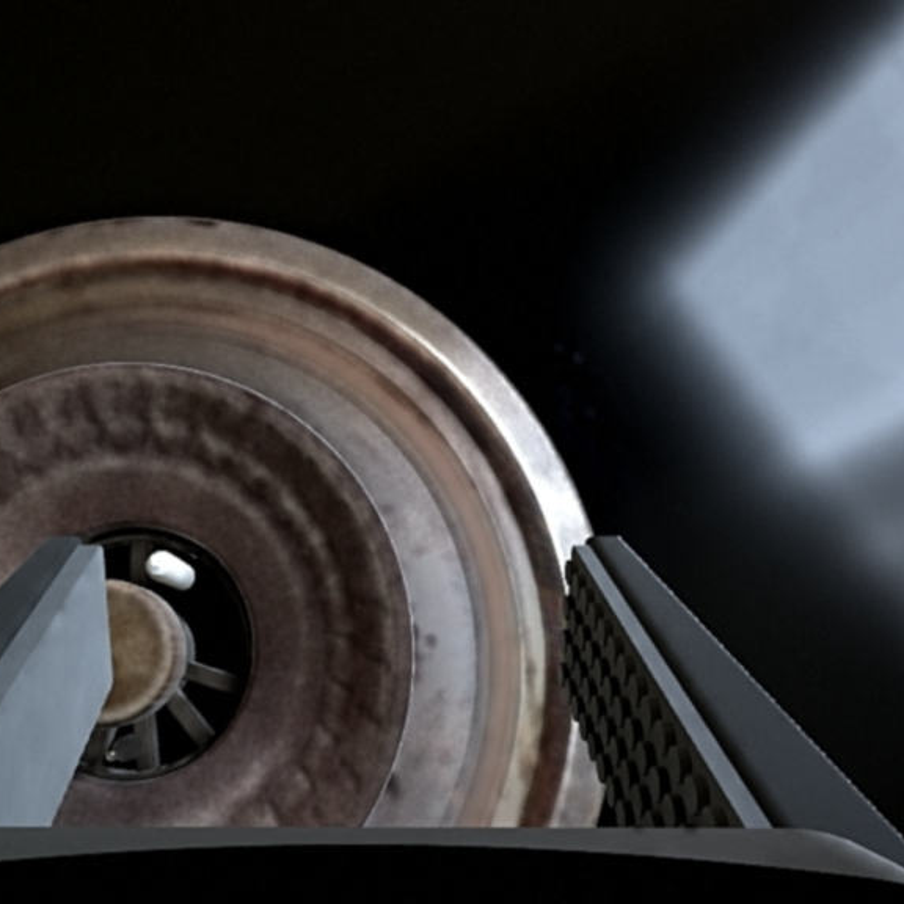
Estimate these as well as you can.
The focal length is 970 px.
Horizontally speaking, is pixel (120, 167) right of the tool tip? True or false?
False
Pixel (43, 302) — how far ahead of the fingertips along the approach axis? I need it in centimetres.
Roughly 11.4 centimetres.
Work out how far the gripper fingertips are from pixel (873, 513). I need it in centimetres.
Close to 15.8 centimetres.
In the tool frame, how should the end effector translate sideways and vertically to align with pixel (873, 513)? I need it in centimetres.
It's 12.6 centimetres right and 2.2 centimetres down.
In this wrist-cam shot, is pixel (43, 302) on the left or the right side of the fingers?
Looks like left.
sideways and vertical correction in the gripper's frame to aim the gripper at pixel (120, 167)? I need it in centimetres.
Go 5.6 centimetres left and 5.6 centimetres up.
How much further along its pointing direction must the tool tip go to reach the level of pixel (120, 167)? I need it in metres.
Looks like 0.137 metres.
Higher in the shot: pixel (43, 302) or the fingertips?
In the shot, pixel (43, 302) appears higher than the fingertips.
